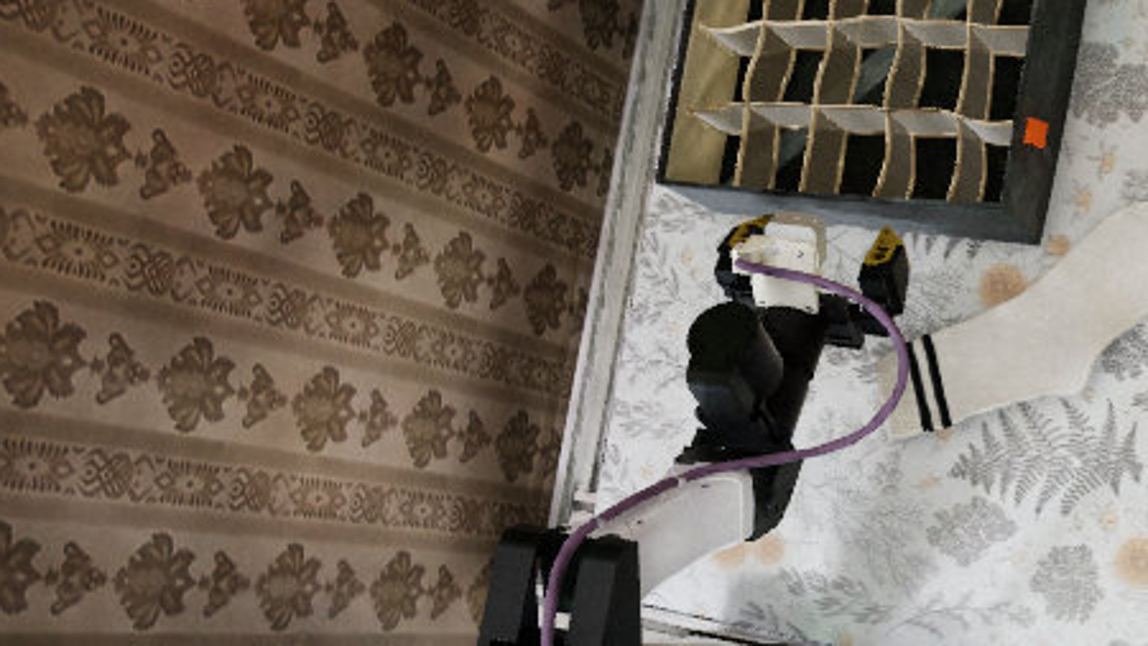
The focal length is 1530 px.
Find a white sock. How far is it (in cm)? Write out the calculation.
Location: (947, 366)
Opposite edges: (1016, 296), (1076, 391)
Apparent span = √((1076 − 1016)² + (391 − 296)²) = 112 px
True span ≈ 9.6 cm
Distance from the camera = focal length × true span ÷ apparent span = 1530 × 9.6 ÷ 112 = 131.1 cm
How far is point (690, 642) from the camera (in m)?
1.102
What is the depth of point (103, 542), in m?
1.043
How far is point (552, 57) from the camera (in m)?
1.433
